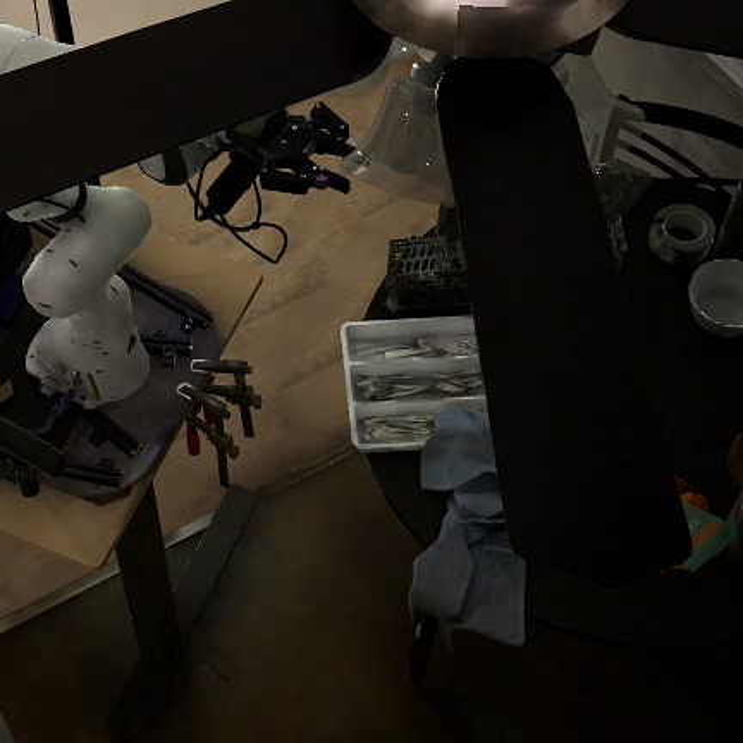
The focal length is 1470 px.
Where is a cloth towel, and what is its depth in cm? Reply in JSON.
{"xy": [461, 458], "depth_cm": 267.8}
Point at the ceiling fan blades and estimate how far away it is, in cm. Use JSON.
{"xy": [561, 485], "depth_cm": 115.5}
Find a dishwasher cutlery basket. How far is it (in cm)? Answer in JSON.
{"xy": [439, 264], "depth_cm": 284.9}
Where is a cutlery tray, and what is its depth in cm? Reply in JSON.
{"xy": [458, 331], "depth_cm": 291.1}
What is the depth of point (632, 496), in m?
1.157
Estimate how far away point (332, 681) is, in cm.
330.6
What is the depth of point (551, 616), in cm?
257.7
